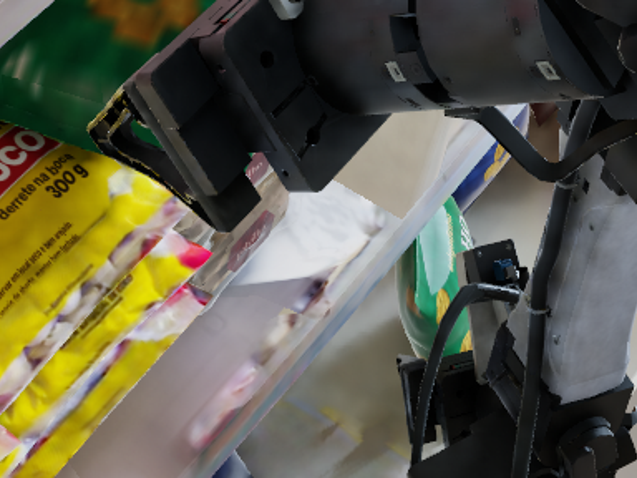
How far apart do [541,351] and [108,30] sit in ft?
0.998

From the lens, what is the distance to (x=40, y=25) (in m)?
0.764

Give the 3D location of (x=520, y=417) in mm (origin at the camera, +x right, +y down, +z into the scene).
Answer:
(115, 102, 877)

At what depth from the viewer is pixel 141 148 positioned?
0.557 meters

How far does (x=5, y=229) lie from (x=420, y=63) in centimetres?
32.7

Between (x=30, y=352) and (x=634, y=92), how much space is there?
0.369m

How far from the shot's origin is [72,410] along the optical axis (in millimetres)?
810

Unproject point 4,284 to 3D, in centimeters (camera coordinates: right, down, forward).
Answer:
(-14.7, 2.1, 72.3)

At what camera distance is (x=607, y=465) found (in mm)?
938

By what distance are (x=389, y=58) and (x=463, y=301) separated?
1.739 ft

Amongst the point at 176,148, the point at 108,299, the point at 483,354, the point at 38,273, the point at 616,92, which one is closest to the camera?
the point at 616,92

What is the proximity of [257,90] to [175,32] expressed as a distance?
0.259 m

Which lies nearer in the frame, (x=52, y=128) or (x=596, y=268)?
(x=52, y=128)

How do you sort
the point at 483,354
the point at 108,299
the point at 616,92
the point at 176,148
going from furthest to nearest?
the point at 483,354, the point at 108,299, the point at 176,148, the point at 616,92

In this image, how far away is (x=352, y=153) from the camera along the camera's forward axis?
52.0 cm

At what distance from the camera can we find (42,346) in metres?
0.728

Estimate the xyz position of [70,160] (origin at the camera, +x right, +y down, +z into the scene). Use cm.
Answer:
(-12.3, -3.9, 76.9)

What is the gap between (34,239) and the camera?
73.8cm

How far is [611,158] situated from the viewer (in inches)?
29.56

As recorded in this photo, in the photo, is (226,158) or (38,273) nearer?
(226,158)

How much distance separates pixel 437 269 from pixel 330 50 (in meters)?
0.681

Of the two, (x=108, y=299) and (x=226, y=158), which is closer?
(x=226, y=158)

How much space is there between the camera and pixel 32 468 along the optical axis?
2.603 feet
